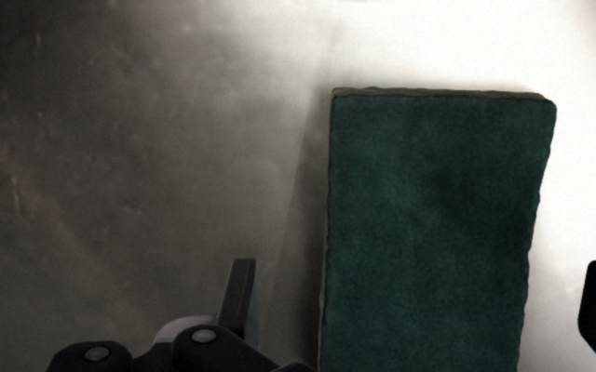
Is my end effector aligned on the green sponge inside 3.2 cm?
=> yes
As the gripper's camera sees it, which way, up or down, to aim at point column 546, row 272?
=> down
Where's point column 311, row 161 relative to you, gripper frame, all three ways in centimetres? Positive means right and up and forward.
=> -2.8, 1.9, 5.1
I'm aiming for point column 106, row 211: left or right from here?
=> left
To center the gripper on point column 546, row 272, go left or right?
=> right
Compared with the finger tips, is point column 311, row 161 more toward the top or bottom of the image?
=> top
